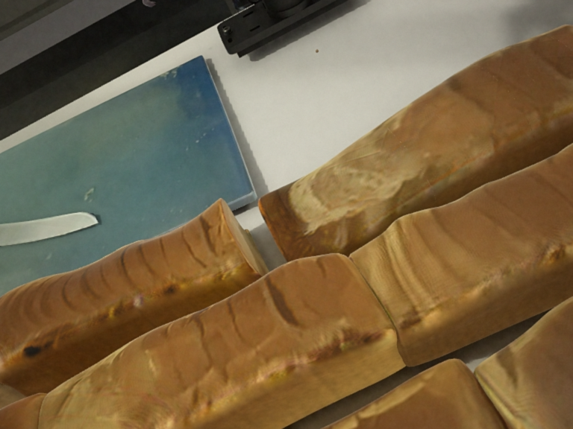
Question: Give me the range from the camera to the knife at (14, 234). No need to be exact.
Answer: That's 77 cm.

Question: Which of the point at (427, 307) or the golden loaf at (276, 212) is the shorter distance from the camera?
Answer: The point at (427, 307), by the look of it.

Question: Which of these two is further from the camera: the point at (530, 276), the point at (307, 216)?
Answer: The point at (307, 216) is farther.

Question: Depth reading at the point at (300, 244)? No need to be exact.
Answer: 54 cm, roughly.

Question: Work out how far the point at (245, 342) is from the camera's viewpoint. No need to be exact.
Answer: Roughly 45 cm from the viewpoint.

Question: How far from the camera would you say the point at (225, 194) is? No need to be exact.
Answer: The camera is 67 cm from the point at (225, 194).

